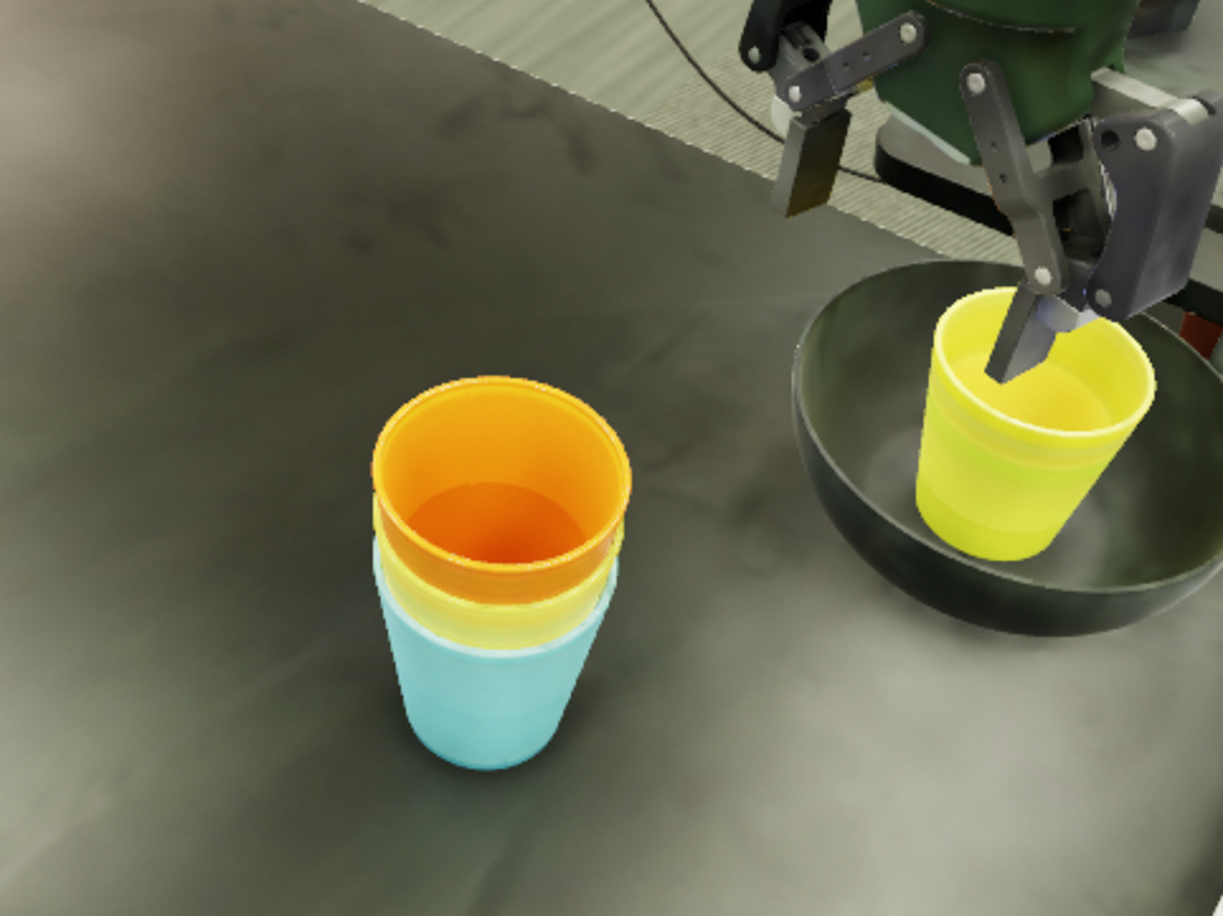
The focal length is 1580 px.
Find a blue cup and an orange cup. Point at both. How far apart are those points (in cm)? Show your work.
Blue cup: pixel (526, 686), depth ≈ 49.3 cm
Orange cup: pixel (534, 511), depth ≈ 53.0 cm
Difference in the image plane ≈ 5.0 cm
Depth difference = 53.0 - 49.3 = 3.7 cm
Straight-line distance = √(difference in the image plane² + depth difference²) = √(5.0² + 3.7²) = 6.2 cm
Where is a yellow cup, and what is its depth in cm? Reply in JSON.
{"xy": [483, 620], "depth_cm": 46.7}
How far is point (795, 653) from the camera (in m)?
0.58
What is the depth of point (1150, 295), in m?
0.42
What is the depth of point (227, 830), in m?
0.52
